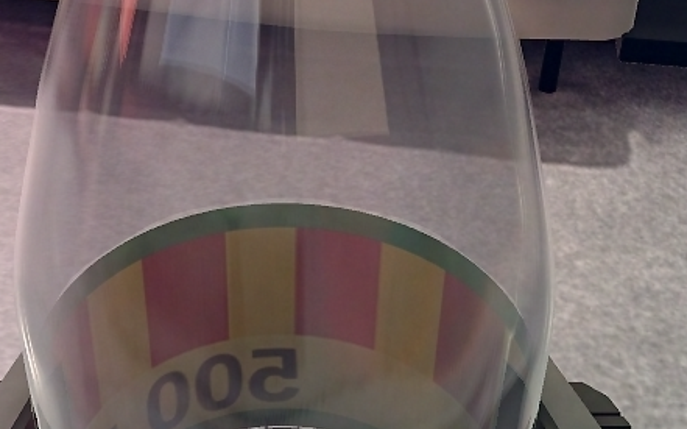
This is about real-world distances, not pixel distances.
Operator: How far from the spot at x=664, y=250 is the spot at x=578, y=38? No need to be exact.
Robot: approx. 28 centimetres
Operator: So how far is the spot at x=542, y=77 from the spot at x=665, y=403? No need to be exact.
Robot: approx. 50 centimetres
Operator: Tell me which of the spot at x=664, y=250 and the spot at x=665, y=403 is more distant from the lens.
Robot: the spot at x=664, y=250
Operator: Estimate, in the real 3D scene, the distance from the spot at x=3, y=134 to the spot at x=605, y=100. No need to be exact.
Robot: approx. 70 centimetres
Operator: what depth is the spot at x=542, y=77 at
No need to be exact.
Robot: approx. 123 centimetres
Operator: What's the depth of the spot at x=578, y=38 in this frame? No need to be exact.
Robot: approx. 115 centimetres
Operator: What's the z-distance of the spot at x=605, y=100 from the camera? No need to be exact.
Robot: approx. 122 centimetres
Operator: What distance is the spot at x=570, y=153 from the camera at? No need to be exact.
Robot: approx. 113 centimetres
